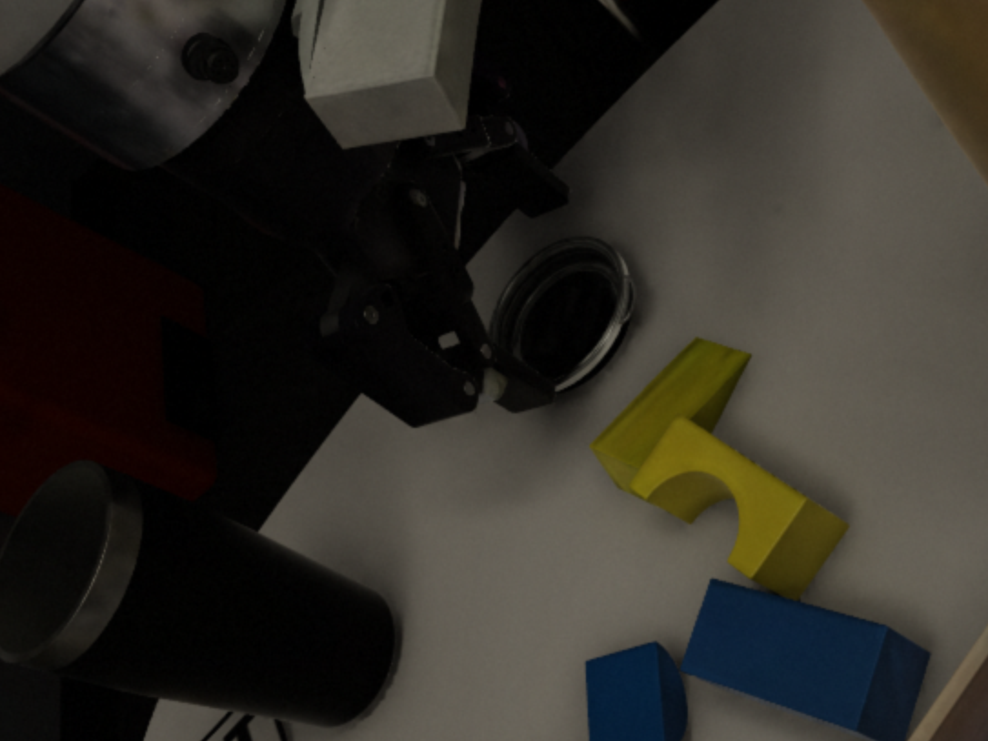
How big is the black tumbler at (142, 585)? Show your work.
Physical size: about 14.9 cm
Endpoints: (2, 549), (394, 652)
Size in pixels = sqrt((394 - 2)^2 + (652 - 549)^2) = 405 px
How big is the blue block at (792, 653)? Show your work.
Physical size: about 6.6 cm
Endpoints: (697, 620), (917, 697)
Size in pixels = sqrt((917 - 697)^2 + (697 - 620)^2) = 233 px
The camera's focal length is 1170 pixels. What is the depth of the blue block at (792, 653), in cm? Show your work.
Distance = focal length * physical size / size in pixels = 1170 * 6.6 / 233 = 33.1 cm
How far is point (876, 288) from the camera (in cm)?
39.8
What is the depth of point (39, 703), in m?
1.774
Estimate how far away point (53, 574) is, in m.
0.427
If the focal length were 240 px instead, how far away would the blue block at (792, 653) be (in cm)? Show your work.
Distance = focal length * physical size / size in pixels = 240 * 6.6 / 233 = 6.8 cm
